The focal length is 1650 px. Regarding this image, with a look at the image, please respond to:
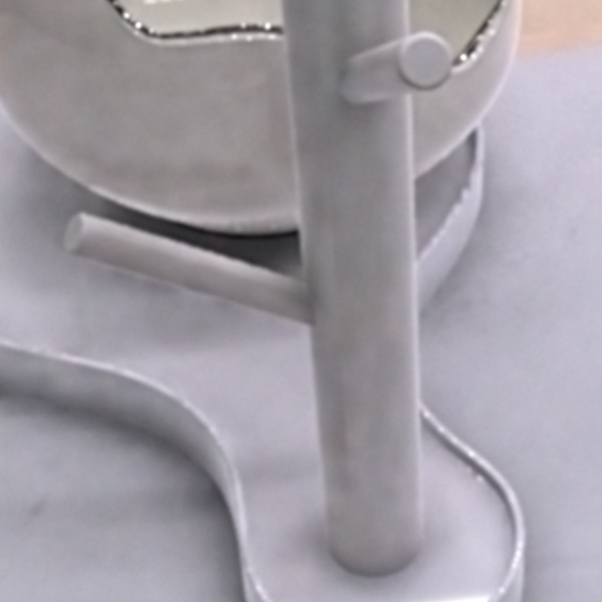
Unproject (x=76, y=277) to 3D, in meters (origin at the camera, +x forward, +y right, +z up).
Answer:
(0.405, -0.055, 0.006)

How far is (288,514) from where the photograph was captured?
13.68 inches

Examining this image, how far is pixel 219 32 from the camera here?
342mm

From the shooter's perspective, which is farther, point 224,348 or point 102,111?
point 224,348

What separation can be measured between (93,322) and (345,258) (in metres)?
0.13

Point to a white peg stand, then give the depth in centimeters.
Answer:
(260,405), 37.1 centimeters

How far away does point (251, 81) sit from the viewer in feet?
1.13

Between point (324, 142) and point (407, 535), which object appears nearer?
point (324, 142)

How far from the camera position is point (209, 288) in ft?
0.92

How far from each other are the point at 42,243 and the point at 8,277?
14 millimetres

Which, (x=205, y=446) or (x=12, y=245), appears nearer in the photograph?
(x=205, y=446)

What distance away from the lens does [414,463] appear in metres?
0.32

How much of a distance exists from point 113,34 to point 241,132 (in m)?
0.03

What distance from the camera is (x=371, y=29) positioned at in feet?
0.81

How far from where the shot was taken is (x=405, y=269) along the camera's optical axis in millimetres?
284

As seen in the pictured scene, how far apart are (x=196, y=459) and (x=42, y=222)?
8.3 cm

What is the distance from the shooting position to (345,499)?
321 mm

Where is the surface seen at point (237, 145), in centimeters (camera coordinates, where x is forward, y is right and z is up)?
(35.6, -1.4, 3.3)
